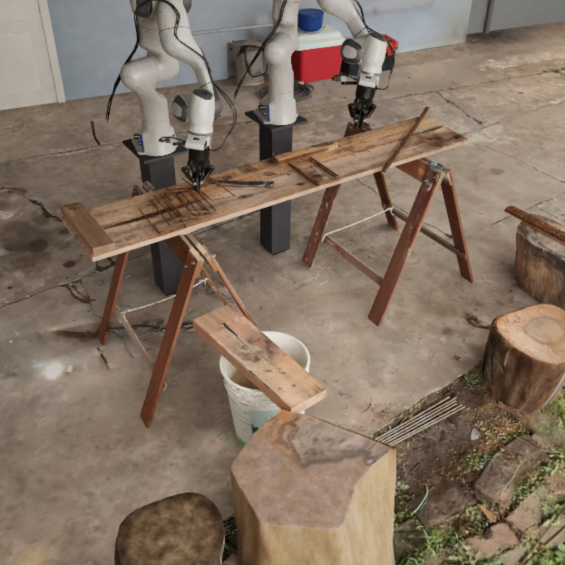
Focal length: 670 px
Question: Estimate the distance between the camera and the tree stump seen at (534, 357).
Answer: Looks like 2.46 m.

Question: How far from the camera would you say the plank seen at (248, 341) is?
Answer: The depth is 2.38 m.

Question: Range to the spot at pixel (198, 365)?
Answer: It's about 2.87 m away.

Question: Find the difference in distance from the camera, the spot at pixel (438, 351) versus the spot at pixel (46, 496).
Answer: Roughly 0.57 m farther from the camera.

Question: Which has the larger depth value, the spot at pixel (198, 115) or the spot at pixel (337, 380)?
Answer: It's the spot at pixel (337, 380).

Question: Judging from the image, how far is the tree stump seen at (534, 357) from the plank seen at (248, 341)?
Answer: ~1.05 m

